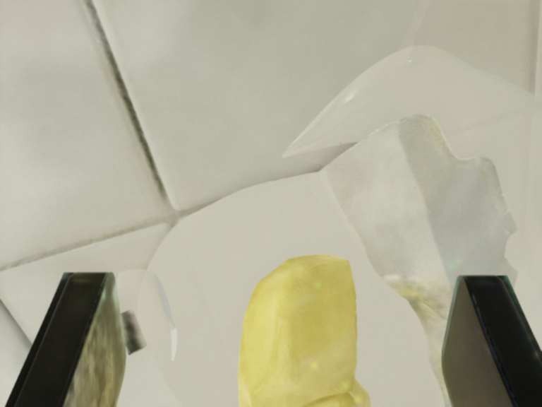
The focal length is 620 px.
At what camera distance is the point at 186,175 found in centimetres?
17.3

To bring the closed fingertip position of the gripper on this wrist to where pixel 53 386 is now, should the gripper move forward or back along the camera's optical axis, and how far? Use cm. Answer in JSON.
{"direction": "back", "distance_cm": 2.8}

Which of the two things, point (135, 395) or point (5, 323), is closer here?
point (5, 323)

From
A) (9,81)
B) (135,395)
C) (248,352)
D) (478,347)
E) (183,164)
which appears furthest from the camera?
(135,395)

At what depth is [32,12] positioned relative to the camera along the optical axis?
14.0 centimetres

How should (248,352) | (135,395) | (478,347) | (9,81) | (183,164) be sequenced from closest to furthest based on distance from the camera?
(478,347), (9,81), (183,164), (248,352), (135,395)

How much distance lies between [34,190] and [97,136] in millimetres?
23

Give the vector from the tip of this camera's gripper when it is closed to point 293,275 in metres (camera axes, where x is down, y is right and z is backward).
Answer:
(0.005, 0.005, -0.079)

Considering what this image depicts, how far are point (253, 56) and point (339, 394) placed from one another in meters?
0.11

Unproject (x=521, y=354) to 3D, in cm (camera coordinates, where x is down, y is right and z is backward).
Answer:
(2.0, 3.3, -8.2)

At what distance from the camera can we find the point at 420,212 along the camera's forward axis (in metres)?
0.18

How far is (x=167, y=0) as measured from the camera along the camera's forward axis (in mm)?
145

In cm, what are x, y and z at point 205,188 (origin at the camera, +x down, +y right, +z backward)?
(-0.4, -1.9, -17.7)

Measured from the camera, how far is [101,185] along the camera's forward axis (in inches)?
6.66

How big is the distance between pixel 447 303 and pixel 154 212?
0.10 metres

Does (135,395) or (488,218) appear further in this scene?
(135,395)

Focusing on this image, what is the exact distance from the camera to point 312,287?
184 millimetres

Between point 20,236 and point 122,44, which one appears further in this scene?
point 20,236

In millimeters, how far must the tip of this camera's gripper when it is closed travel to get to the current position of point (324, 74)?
79

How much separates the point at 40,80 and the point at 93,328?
84 mm

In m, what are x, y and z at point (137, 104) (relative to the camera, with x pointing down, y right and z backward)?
(-0.025, -0.034, -0.158)

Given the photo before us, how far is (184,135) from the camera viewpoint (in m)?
0.17

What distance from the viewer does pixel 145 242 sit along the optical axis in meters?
0.18

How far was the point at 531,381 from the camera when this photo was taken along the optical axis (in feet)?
0.26

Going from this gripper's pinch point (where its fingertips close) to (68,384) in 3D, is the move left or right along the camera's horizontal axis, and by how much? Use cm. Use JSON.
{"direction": "left", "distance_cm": 2.7}

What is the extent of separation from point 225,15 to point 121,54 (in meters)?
0.03

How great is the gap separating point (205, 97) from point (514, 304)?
0.10 metres
